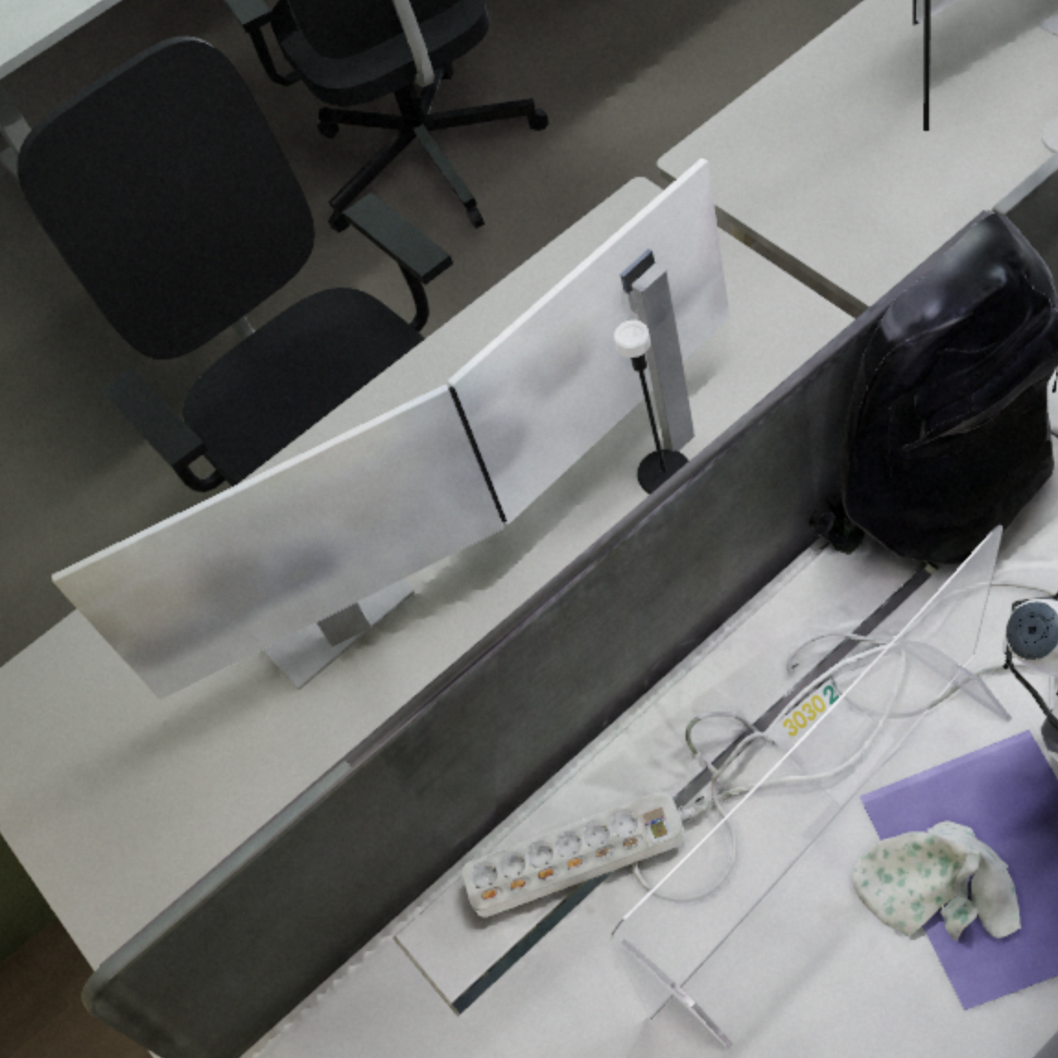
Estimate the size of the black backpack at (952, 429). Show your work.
Physical span ≈ 50.8 cm
Opposite edges: (911, 558), (1017, 229)
Span in the image = √((1017 − 911)² + (558 − 229)²) = 346 px
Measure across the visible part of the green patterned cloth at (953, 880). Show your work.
Physical span ≈ 20.2 cm
Opposite edges: (855, 889), (1009, 876)
Span in the image = √((1009 − 855)² + (889 − 876)²) = 155 px
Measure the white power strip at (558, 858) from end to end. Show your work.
Physical span ≈ 33.5 cm
Opposite edges: (468, 892), (694, 809)
Span in the image = √((694 − 468)² + (892 − 809)²) = 241 px
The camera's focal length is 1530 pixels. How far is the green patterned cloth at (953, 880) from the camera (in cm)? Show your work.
Distance = focal length × physical span / span in the image = 1530 × 20.2 / 155 = 199.4 cm
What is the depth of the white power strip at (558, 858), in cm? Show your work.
Distance = focal length × physical span / span in the image = 1530 × 33.5 / 241 = 212.7 cm
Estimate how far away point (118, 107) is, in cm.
270.5
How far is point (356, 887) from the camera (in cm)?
203.0
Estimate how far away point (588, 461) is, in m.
2.532
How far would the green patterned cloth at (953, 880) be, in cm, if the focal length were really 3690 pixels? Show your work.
Distance = focal length × physical span / span in the image = 3690 × 20.2 / 155 = 480.9 cm
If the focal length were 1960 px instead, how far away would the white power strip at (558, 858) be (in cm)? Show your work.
Distance = focal length × physical span / span in the image = 1960 × 33.5 / 241 = 272.4 cm
